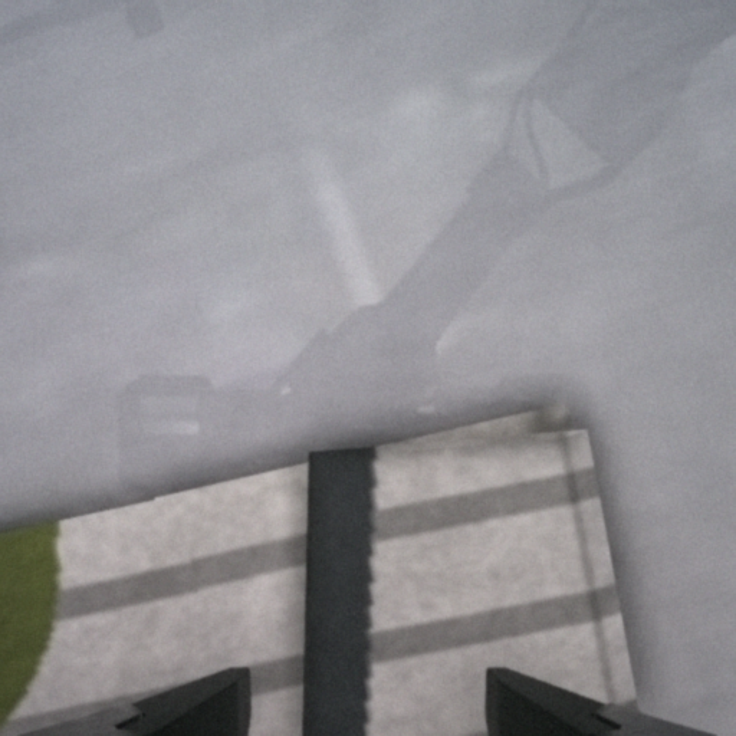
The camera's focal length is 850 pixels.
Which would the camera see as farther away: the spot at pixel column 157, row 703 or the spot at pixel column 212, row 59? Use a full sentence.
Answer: As for the spot at pixel column 157, row 703 and the spot at pixel column 212, row 59, the farther away is the spot at pixel column 212, row 59.
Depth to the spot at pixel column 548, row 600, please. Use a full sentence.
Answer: In camera coordinates, the spot at pixel column 548, row 600 has a depth of 182 mm.
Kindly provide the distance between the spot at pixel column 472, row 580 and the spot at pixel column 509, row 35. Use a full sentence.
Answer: In the real scene, the spot at pixel column 472, row 580 and the spot at pixel column 509, row 35 are separated by 117 mm, point to point.
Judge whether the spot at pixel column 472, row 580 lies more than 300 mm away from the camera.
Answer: No
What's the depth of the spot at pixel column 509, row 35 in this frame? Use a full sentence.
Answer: Seen from the camera, the spot at pixel column 509, row 35 lies at a depth of 181 mm.
